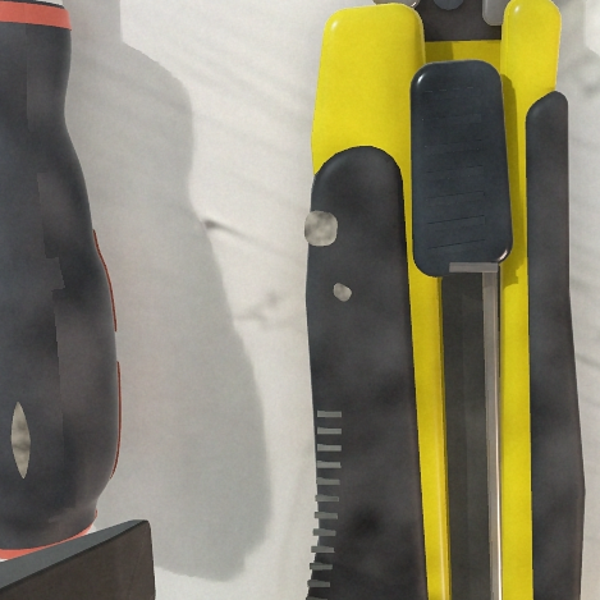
In my own camera frame, to point at pixel (x=264, y=60) I have to go up.
The Euclidean distance from the gripper fingertips to pixel (x=386, y=461) is 0.016 m.
Along the tool axis, pixel (x=264, y=60) sits beyond the tool tip by 0.026 m.
From the hand's current position, pixel (x=264, y=60) is to the left.
